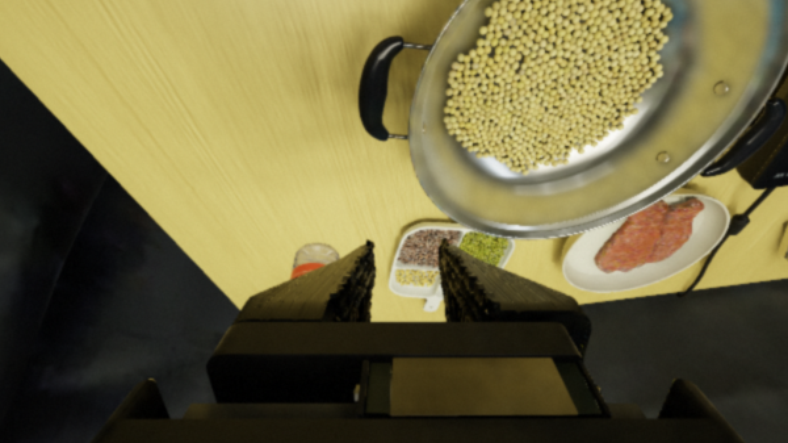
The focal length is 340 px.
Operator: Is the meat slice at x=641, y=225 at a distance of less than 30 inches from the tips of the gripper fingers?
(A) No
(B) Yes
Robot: B
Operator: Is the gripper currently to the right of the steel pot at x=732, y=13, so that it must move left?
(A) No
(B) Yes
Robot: A
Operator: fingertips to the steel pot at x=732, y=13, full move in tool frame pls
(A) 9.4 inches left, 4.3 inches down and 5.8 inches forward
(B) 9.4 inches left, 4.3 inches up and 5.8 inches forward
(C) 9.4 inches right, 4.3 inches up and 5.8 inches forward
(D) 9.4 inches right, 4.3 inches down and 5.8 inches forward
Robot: C
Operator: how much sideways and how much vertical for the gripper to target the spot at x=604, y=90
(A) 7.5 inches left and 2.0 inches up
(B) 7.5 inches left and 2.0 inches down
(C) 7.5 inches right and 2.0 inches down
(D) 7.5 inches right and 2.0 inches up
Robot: D
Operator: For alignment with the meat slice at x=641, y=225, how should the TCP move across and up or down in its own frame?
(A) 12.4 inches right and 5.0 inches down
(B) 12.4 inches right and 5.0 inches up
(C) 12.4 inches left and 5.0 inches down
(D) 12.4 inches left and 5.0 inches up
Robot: A
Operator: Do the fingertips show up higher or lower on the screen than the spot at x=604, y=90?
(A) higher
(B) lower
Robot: B
